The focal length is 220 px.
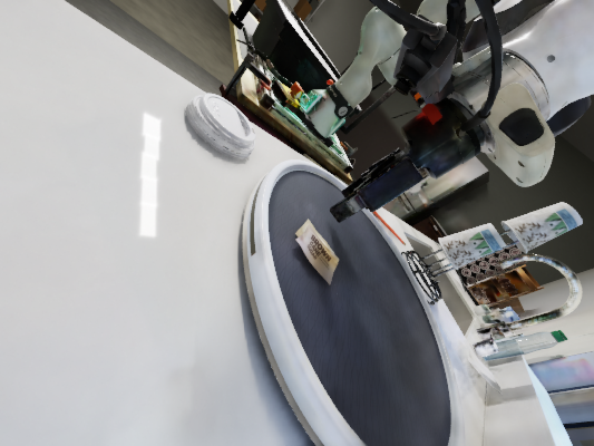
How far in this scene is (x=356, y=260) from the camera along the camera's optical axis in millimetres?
352

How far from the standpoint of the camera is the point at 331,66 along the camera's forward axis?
1.135 m

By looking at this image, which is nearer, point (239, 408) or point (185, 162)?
point (239, 408)

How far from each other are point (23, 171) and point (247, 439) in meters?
0.206

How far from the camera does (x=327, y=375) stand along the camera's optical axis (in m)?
0.187

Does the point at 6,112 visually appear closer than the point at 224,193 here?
Yes

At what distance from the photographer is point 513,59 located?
17.9 cm

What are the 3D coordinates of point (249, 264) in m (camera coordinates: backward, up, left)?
(-0.205, -0.037, 0.041)

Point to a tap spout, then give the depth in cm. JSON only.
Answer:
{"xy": [522, 322], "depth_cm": 78.1}

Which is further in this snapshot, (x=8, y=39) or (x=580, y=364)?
(x=580, y=364)

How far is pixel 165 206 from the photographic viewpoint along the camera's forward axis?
0.190m

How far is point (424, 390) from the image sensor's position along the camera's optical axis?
0.285 metres

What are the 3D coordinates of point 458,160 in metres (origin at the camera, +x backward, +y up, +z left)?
(-0.225, 0.067, -0.171)

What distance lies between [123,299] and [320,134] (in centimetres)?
84.0

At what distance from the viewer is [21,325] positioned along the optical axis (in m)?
0.108

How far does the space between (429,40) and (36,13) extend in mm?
319

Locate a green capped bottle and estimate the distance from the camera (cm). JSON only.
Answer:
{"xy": [541, 341], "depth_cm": 62.3}

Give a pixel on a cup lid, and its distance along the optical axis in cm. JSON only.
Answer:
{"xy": [220, 117], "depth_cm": 27.8}

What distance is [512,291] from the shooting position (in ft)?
4.438

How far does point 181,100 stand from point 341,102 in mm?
636
